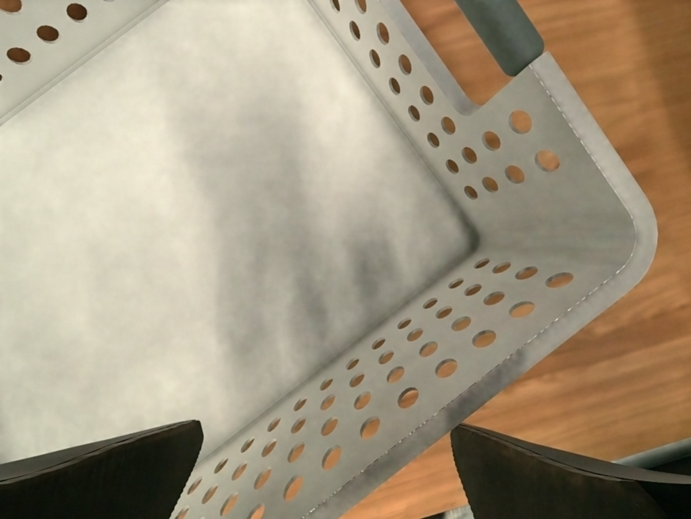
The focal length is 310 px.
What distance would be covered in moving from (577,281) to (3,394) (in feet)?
0.824

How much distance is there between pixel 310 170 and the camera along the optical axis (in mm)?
157

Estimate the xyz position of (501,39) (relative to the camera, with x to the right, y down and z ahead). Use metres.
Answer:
(0.041, -0.058, 0.083)

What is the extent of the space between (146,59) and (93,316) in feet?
0.418

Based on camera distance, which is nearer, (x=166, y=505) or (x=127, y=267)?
(x=166, y=505)

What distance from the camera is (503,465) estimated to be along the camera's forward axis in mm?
76

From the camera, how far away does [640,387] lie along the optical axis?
0.573ft

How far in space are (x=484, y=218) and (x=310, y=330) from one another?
0.101 m

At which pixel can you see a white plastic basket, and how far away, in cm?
[261, 165], 15.6 cm

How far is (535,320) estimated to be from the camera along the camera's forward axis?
9.0 cm

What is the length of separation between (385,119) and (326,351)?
121 millimetres

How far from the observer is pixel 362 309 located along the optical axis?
0.161 meters

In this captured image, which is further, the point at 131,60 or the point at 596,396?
the point at 596,396

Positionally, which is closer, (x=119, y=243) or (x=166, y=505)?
(x=166, y=505)

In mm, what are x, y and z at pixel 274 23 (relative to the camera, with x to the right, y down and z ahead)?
(-35, -115, 153)

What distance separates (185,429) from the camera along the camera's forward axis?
4.00 inches

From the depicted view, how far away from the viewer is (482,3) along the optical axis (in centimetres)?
8.1

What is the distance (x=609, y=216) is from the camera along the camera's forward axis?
91 millimetres
